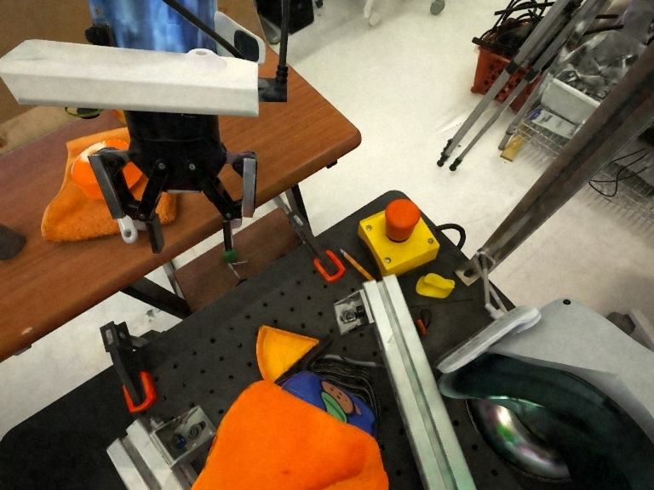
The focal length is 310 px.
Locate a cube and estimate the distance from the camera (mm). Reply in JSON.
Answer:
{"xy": [312, 393], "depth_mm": 224}

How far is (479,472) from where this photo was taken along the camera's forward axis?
0.304 meters

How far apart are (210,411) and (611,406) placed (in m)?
0.367

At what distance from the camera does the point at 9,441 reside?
36.7 centimetres

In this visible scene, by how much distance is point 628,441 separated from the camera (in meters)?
0.220

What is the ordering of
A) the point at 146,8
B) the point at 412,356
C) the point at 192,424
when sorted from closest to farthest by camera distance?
the point at 146,8, the point at 412,356, the point at 192,424

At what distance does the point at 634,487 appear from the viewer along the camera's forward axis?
0.209 metres

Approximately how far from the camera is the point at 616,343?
24.1cm

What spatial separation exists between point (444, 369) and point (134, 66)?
290mm

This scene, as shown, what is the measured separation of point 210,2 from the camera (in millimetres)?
230

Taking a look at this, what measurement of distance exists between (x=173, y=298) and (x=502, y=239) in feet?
3.211

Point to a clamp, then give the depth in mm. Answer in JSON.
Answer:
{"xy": [135, 395], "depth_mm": 348}

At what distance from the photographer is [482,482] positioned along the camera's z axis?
301 mm

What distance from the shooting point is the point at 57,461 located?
1.158 feet

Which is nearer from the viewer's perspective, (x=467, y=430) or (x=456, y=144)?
(x=467, y=430)

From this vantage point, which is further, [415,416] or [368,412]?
[415,416]

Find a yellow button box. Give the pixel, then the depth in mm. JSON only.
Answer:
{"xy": [398, 245], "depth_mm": 370}

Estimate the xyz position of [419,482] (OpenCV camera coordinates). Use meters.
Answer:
(0.090, 0.232, 0.305)

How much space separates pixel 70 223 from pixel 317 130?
0.362 m

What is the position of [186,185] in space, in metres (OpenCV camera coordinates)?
(-0.133, -0.057, 0.295)
